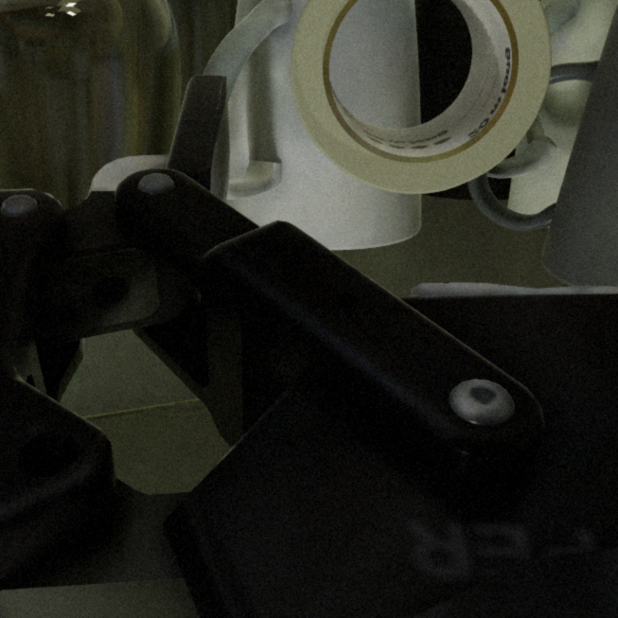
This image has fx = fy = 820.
L/R of point (127,431) w.r.t. gripper - left
point (459,248) lateral side vs the fingertips - right
point (434,244) observed depth - 576 millimetres
lens-to-point (459,248) distance - 583 millimetres
forward gap from the gripper tips along the gripper's axis to point (127,431) - 183 millimetres
